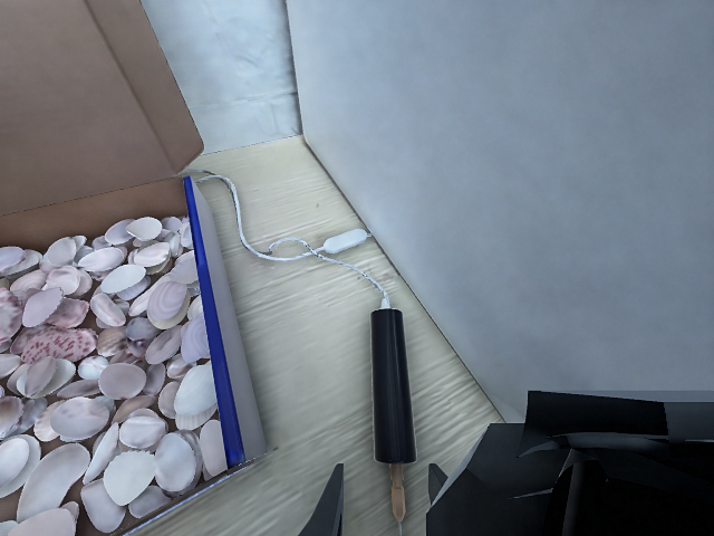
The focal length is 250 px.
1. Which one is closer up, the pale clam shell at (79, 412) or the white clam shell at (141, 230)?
pale clam shell
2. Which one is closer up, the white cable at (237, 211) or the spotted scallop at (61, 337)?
spotted scallop
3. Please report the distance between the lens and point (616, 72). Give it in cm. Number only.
6.1
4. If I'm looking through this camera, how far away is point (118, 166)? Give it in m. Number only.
0.185
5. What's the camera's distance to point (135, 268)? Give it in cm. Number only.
18.6
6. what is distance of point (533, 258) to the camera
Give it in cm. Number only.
9.8
